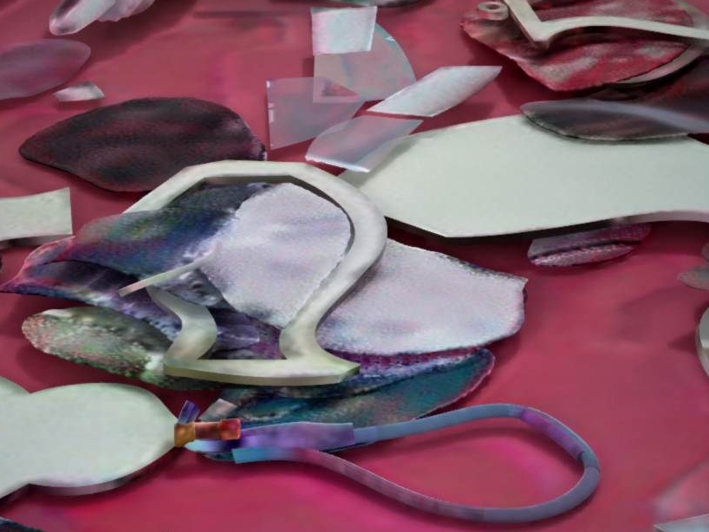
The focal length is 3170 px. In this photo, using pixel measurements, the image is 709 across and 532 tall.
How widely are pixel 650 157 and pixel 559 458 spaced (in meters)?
0.154

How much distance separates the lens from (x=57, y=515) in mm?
769

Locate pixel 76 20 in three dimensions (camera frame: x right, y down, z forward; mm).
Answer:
(-86, -76, 982)

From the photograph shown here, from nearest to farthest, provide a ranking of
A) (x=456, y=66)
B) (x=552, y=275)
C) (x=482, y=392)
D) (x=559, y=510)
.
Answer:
(x=559, y=510), (x=482, y=392), (x=552, y=275), (x=456, y=66)

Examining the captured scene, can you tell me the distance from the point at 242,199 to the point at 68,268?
5.8 cm

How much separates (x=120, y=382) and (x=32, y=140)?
14.5 centimetres

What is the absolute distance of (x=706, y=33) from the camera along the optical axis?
974 mm

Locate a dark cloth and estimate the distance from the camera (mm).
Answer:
(142, 159), 930 mm

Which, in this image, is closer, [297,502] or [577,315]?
[297,502]

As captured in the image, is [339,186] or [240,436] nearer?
[240,436]

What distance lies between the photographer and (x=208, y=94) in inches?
38.32

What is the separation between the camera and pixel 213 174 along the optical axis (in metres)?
0.898

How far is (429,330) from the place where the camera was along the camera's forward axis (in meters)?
0.826

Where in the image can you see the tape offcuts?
[341,61]

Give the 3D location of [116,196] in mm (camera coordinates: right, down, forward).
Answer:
(-69, -20, 916)

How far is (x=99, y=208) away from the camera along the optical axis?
90.9 centimetres

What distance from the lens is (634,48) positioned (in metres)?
0.972

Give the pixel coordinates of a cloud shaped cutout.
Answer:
(22, 448)

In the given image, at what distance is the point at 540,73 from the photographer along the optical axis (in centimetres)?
95.8

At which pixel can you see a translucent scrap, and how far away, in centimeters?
(45,56), 99.8 centimeters

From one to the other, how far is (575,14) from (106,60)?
148 millimetres
